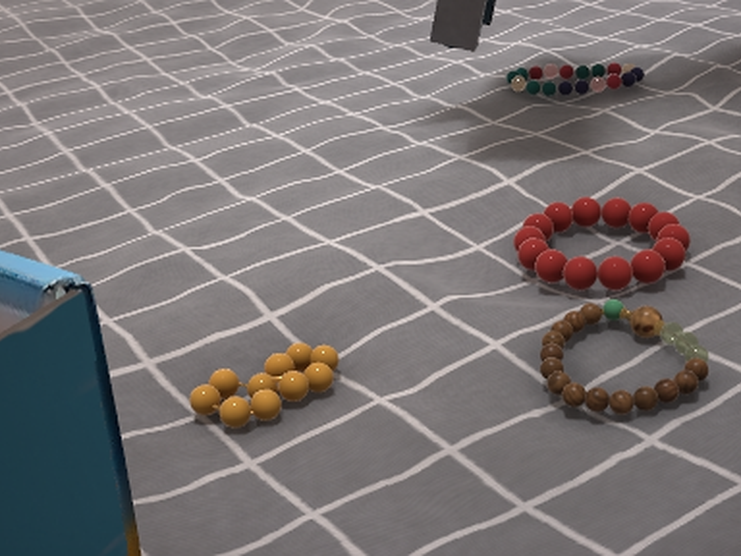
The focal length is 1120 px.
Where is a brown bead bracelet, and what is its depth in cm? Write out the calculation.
Location: (697, 369)
Edge pixels: (542, 346), (708, 370)
Size in the image = sqrt((708 - 542)**2 + (370 - 346)**2) = 168 px
True size ~ 5.6 cm
Distance from the camera = focal length * true size / size in the image = 1120 * 5.6 / 168 = 37.3 cm
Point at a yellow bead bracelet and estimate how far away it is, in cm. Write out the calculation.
Location: (321, 373)
Edge pixels: (195, 411), (339, 362)
Size in the image = sqrt((339 - 195)**2 + (411 - 362)**2) = 152 px
True size ~ 5.3 cm
Distance from the camera = focal length * true size / size in the image = 1120 * 5.3 / 152 = 39.1 cm
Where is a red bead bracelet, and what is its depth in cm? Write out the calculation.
Location: (572, 271)
Edge pixels: (513, 244), (690, 244)
Size in the image = 690 - 513 = 177 px
True size ~ 7.2 cm
Distance from the camera = focal length * true size / size in the image = 1120 * 7.2 / 177 = 45.6 cm
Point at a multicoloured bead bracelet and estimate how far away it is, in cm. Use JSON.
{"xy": [612, 72], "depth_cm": 66.8}
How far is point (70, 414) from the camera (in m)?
0.225
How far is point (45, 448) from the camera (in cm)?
22.2
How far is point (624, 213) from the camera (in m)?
0.485
